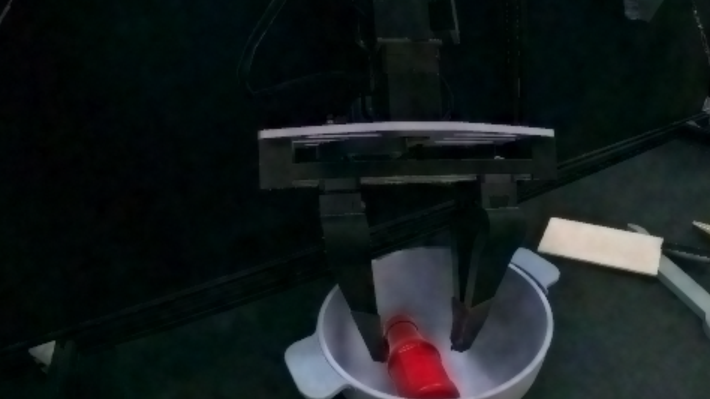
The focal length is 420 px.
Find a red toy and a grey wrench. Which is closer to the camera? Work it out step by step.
Red toy: at (432, 383), depth ~ 17.7 cm
Grey wrench: at (680, 278), depth ~ 25.9 cm
Comparison: 17.7 < 25.9
Closer to the camera: red toy
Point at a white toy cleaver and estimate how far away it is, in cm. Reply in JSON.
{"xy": [586, 248], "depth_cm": 31.6}
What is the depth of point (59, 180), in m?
0.23
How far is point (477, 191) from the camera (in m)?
0.20
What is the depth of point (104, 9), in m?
0.21
